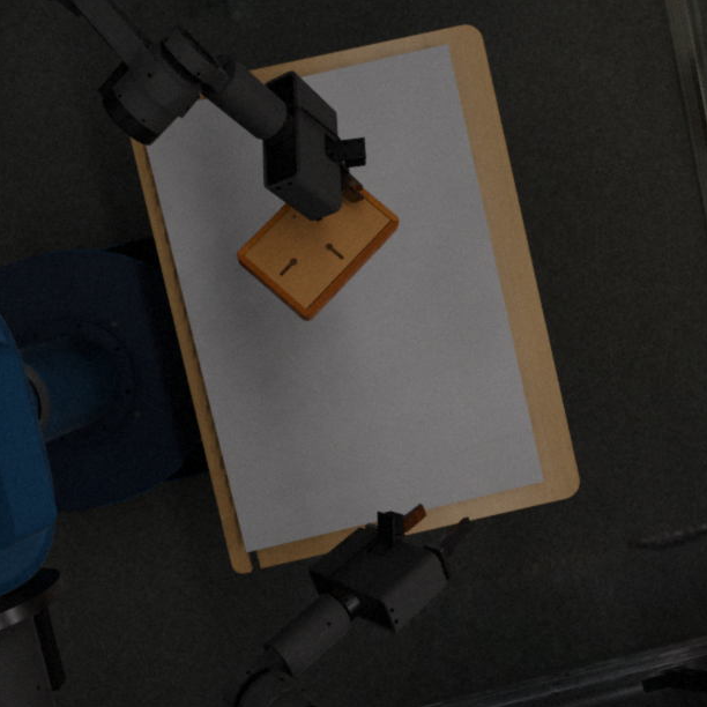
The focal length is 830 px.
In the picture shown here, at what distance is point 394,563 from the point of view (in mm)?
897

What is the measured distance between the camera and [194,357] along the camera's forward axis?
1370 mm

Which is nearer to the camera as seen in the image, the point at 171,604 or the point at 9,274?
the point at 9,274

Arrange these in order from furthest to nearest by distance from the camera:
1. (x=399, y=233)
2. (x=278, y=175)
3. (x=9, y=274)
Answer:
1. (x=9, y=274)
2. (x=399, y=233)
3. (x=278, y=175)

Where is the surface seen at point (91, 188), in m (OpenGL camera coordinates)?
(-0.600, 0.378, -1.888)

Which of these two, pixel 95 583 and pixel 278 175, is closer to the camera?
pixel 278 175

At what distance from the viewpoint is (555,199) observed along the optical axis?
193.4 cm

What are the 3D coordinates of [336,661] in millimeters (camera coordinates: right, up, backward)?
(-40, -739, -1986)

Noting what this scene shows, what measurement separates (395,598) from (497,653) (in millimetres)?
1277

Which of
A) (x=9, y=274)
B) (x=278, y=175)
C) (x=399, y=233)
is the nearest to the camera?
(x=278, y=175)

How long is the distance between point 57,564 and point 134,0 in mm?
1314

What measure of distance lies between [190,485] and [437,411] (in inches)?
32.00

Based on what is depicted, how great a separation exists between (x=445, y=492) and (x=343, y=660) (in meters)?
0.818

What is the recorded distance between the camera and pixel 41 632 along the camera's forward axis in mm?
908

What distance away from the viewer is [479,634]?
199.6 cm

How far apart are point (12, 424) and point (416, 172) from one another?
864 millimetres

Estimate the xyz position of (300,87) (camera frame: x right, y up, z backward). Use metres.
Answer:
(-0.057, 0.288, -0.890)

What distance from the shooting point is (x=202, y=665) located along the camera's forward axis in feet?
6.472

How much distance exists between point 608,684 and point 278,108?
172.9 cm

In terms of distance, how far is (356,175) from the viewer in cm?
132.7

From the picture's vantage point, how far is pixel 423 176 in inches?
52.44

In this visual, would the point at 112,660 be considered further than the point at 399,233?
Yes

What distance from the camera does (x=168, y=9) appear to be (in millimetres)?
1868
